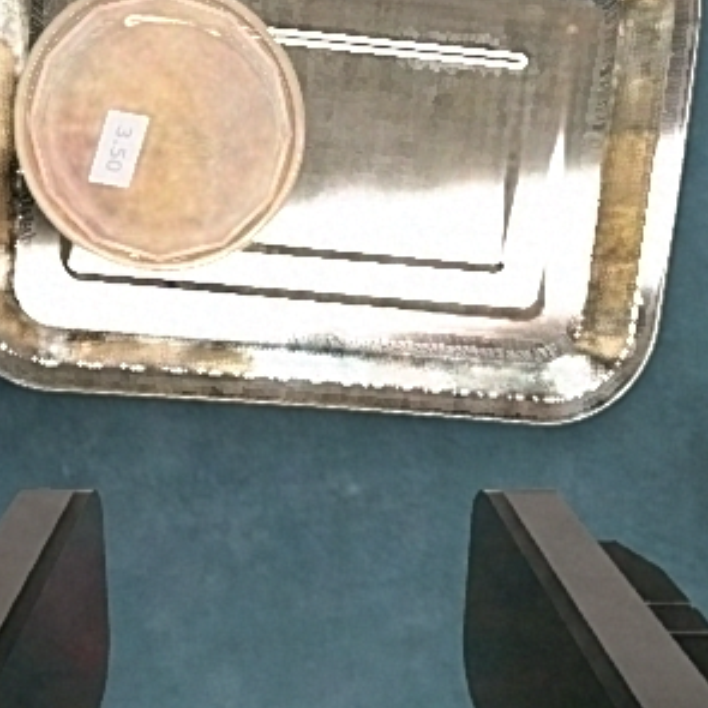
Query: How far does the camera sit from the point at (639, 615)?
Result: Looks like 65 millimetres.
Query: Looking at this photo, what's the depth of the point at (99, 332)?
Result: The depth is 326 millimetres.
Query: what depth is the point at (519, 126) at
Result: About 345 millimetres.
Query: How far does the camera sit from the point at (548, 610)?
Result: 67 millimetres.
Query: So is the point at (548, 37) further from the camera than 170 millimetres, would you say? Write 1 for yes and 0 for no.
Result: 1
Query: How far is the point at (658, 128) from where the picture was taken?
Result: The depth is 338 millimetres.
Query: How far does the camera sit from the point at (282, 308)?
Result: It's 339 millimetres away.
